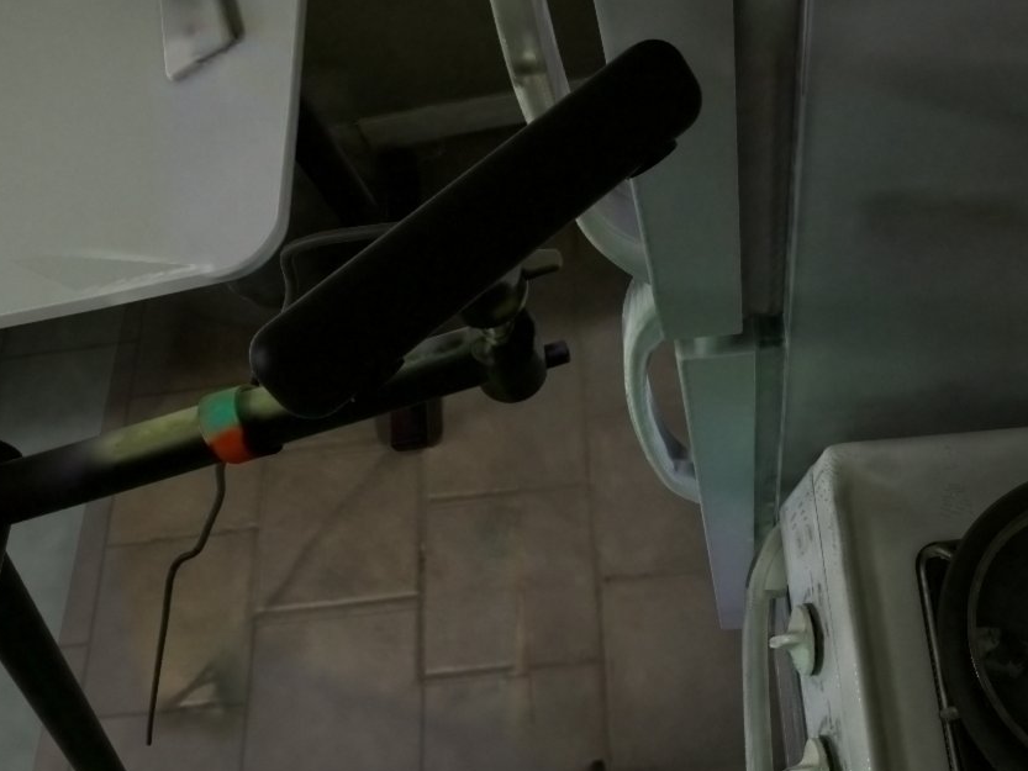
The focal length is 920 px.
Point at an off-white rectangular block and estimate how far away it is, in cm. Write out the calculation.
Location: (206, 16)
Opposite edges: (161, 15), (225, 9)
Size in pixels = √((225 - 161)² + (15 - 9)²) = 64 px
Real size ≈ 8.4 cm
Depth = focal length · real size / size in pixels = 920 · 8.4 / 64 = 120.8 cm
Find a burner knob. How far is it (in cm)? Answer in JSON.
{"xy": [806, 618], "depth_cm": 64.4}
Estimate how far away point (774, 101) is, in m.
0.379
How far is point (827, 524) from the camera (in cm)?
62.9
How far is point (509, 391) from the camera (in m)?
0.403
